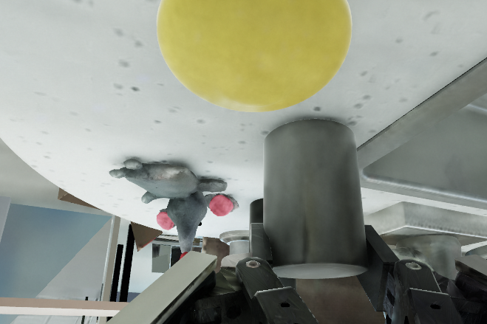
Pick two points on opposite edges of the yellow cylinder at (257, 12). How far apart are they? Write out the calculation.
Actual span ≈ 2.9 cm
Endpoints: (157, 12), (350, 12)
Span in the image = 350 − 157 = 193 px
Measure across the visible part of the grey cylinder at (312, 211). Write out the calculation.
Actual span ≈ 6.9 cm
Endpoints: (303, 119), (319, 278)
Span in the image = √((319 − 303)² + (278 − 119)²) = 160 px
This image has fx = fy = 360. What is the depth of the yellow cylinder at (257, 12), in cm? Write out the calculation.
Depth = focal length × actual span ÷ span in the image = 360 × 2.9 ÷ 193 = 5.4 cm
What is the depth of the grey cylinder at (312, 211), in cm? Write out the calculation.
Depth = focal length × actual span ÷ span in the image = 360 × 6.9 ÷ 160 = 15.5 cm
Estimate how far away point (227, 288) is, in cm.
11.8
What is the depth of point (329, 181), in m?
0.145
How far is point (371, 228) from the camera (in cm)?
16.1
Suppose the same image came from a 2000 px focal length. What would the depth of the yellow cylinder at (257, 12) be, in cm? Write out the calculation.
Depth = focal length × actual span ÷ span in the image = 2000 × 2.9 ÷ 193 = 30.1 cm
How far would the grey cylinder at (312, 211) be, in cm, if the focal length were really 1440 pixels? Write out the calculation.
Depth = focal length × actual span ÷ span in the image = 1440 × 6.9 ÷ 160 = 62.1 cm
